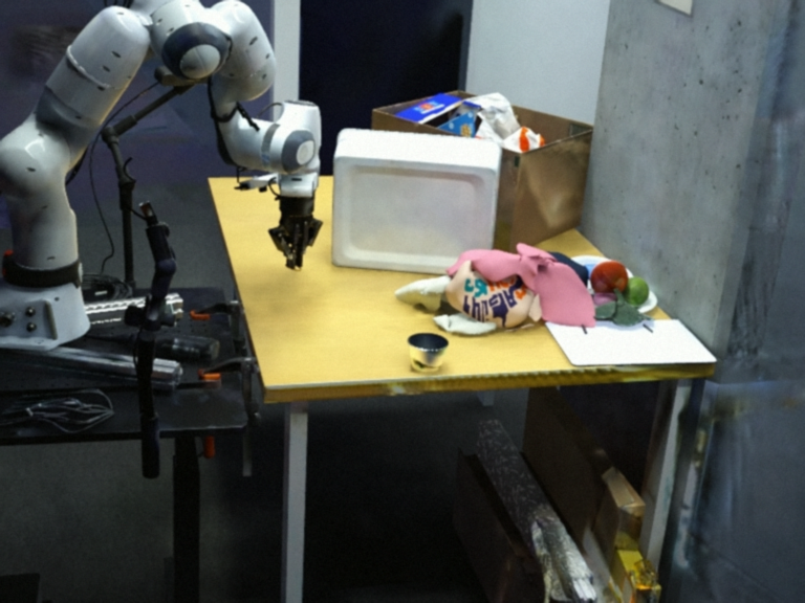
> Width of the steel cup greater than 3 centimeters?
yes
> Give the depth of the white flat board at (x=601, y=352) relative to the camera. Measure in cm. Round it.
231 centimeters
> what depth is the beige cloth bag at (x=517, y=299) at
Measure in cm. Round it.
237 centimeters
> If I drew a straight line from the steel cup at (x=422, y=344) to the storage container at (x=410, y=229), how long would it be (cm)? Round it.
45 centimeters
> From where this photo was taken, how far away is the steel cup (cm)? Round it.
223 centimeters
